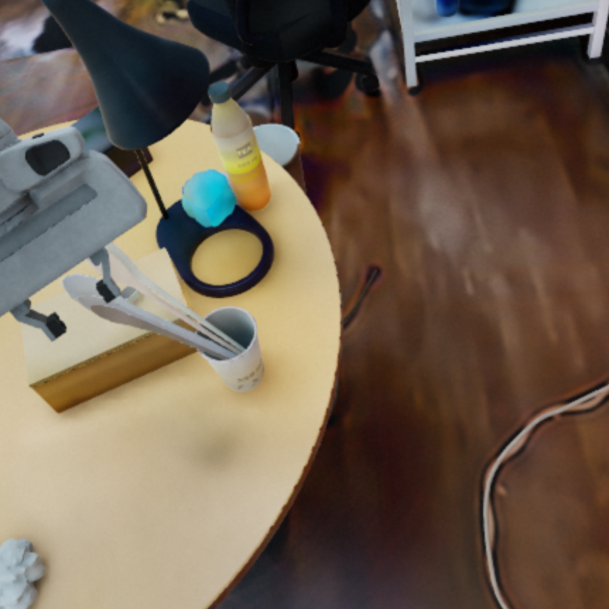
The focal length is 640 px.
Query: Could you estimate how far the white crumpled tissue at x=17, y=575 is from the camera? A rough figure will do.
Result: Approximately 73 cm.
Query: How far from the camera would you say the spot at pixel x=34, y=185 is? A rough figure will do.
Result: Approximately 47 cm.
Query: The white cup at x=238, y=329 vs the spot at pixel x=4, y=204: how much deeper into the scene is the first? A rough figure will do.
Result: Approximately 38 cm.
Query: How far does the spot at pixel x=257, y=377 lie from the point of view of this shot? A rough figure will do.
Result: Approximately 84 cm.
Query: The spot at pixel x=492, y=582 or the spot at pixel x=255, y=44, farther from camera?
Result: The spot at pixel x=255, y=44.
